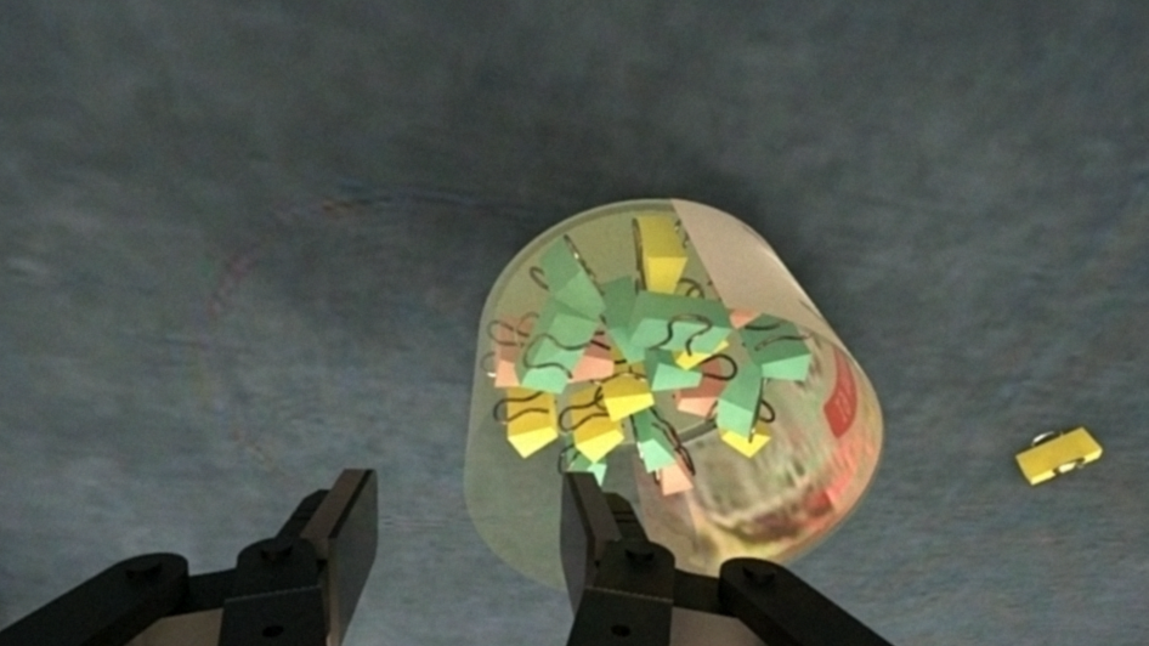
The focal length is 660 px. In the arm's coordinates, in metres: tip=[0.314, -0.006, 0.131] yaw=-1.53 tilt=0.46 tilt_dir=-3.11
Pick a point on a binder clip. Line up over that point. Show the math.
Binder clip: at (1063, 448)
Where the gripper would land: (477, 362)
Error right in the image ≈ 0.194 m
Error up in the image ≈ -0.027 m
Image right, in the arm's axes = (cos(yaw), sin(yaw)) = (cos(-1.53), sin(-1.53)) = (0.041, -0.999)
Image up, in the arm's axes = (-sin(yaw), cos(yaw)) = (0.999, 0.041)
Move = error right × image right + error up × image up = 0.194 × (0.041, -0.999) + (-0.027) × (0.999, 0.041) = (-0.019, -0.195) m
Goal = tip + move = (0.314, -0.006) + (-0.019, -0.195) = (0.295, -0.201) m
Length of the move = √((-0.019)² + (-0.195)²) = 0.196 m
Lined up before moving (within 0.02 m)? 0.196 ≥ 0.02, so no
